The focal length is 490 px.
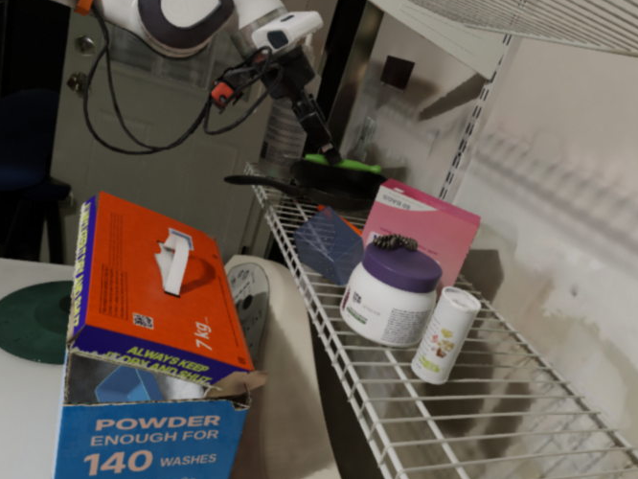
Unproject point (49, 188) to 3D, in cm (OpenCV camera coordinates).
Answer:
(-106.0, -20.7, 208.6)

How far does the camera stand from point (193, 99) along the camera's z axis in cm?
204.0

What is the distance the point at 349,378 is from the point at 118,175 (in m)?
1.45

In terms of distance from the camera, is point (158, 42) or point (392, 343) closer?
point (392, 343)

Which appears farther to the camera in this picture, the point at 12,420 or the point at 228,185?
the point at 228,185

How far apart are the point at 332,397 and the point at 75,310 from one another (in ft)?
2.96

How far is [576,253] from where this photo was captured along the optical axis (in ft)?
2.02

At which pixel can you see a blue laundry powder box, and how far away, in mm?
(178, 448), 495 mm

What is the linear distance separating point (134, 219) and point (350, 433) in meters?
0.75

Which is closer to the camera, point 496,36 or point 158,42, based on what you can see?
point 158,42

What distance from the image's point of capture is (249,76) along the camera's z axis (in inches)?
26.53

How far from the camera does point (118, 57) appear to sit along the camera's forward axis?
1950 mm

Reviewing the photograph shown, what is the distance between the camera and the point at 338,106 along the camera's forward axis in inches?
53.93

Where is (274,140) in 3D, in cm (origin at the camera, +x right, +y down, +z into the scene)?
(-8.1, -18.9, 93.8)

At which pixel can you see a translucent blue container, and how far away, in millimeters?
(323, 244), 592 millimeters

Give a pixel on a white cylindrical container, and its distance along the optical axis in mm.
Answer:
(427, 364), 477 mm

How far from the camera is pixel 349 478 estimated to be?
110.8 cm

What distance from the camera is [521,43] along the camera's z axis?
77.2 centimetres

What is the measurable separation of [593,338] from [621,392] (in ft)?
0.23

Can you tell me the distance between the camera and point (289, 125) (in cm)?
92.3

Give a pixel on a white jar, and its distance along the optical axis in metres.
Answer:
(387, 325), 0.508 metres
